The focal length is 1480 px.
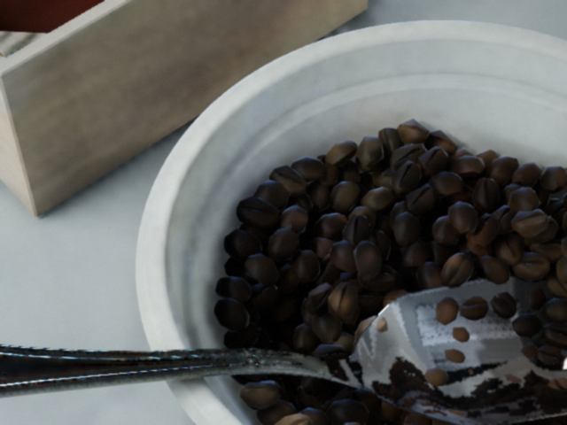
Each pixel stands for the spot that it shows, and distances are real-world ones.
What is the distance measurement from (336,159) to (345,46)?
0.031 m

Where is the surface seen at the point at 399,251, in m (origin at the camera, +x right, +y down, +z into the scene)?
(0.031, 0.011, 0.403)

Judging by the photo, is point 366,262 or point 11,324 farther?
point 11,324

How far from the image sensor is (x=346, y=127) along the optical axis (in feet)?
1.350

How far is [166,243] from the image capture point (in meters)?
0.362

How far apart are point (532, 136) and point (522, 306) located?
1.93 inches

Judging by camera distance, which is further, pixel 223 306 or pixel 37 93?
pixel 37 93

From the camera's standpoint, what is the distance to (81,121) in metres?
0.421

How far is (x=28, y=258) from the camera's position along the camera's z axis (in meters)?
0.428

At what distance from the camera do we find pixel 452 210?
39.3cm

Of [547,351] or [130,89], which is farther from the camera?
[130,89]

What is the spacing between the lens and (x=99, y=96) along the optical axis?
0.419m

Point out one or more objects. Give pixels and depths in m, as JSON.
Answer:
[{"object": "coffee bean", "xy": [290, 194], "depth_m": 0.397}, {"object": "metal spoon", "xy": [400, 348], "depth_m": 0.377}]

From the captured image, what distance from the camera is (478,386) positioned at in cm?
37.5

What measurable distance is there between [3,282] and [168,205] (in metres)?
0.078

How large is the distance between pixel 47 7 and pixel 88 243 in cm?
8.4

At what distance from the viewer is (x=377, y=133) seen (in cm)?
41.5

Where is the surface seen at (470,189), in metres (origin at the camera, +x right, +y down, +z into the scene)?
(0.051, -0.006, 0.407)
